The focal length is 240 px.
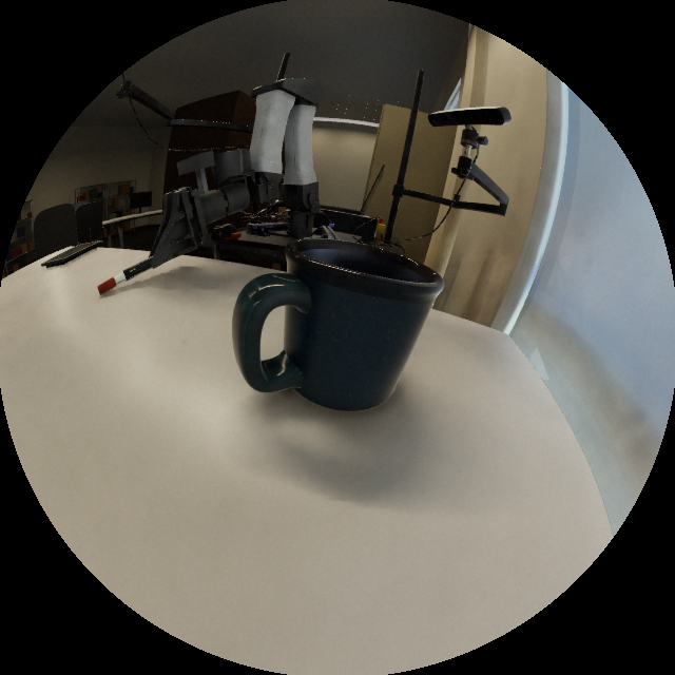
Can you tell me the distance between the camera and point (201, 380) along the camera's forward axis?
15.0 centimetres

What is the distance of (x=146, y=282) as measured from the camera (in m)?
0.270

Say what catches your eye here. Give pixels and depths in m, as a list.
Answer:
- tablet (87, 248): 0.374 m
- dark blue mug (326, 350): 0.128 m

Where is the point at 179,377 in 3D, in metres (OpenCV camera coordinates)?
(-0.118, 0.030, 0.147)

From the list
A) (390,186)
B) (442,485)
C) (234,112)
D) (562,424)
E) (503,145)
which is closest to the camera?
(442,485)

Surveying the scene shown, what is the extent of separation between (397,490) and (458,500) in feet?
0.134

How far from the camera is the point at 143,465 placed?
84mm

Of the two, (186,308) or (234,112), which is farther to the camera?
(234,112)

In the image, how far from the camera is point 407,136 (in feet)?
1.993

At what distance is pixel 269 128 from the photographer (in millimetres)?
299

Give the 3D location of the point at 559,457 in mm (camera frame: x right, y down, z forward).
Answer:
(206, 111, 127)

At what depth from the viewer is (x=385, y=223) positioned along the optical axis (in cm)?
158.9

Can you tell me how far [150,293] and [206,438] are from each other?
0.813ft

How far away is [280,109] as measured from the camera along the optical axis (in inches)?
11.18

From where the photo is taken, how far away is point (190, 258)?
1.264ft

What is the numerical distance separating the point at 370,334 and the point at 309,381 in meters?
0.052

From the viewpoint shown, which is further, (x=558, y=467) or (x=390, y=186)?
(x=390, y=186)

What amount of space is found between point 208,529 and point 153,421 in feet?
0.254
